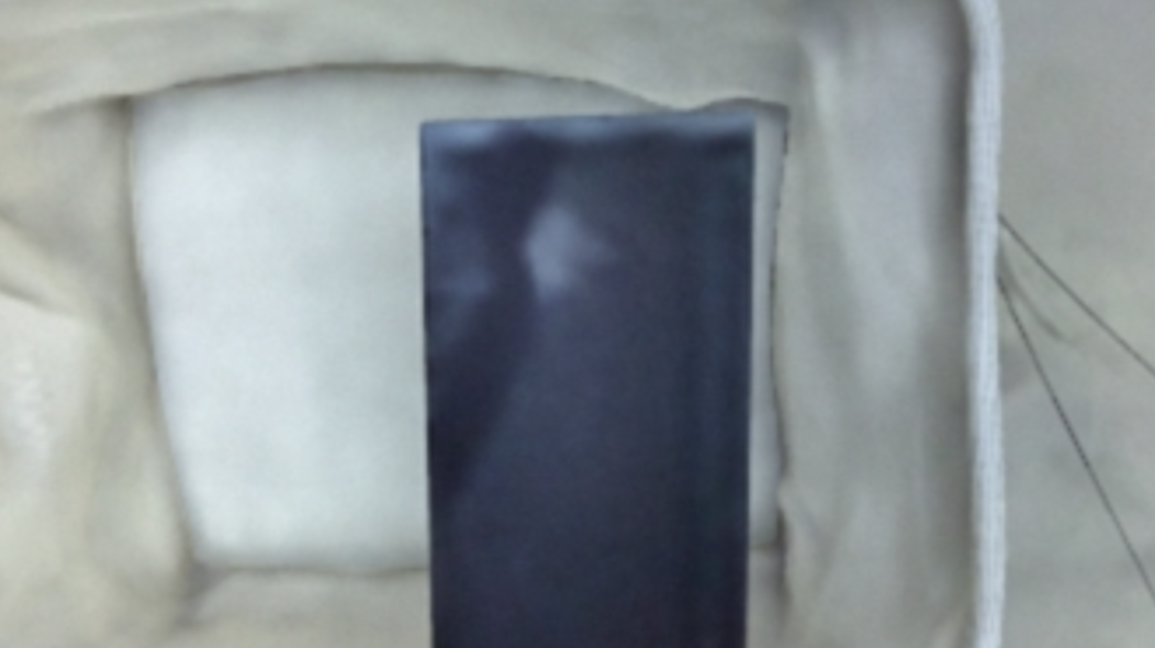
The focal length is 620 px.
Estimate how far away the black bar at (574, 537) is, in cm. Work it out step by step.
Actual size: about 5.3 cm
Edge pixels: (431, 537), (748, 537)
Apparent size = 748 - 431 = 317 px
Distance = focal length * actual size / apparent size = 620 * 5.3 / 317 = 10.4 cm
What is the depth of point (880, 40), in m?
0.18
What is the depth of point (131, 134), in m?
0.25
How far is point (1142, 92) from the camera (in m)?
1.16
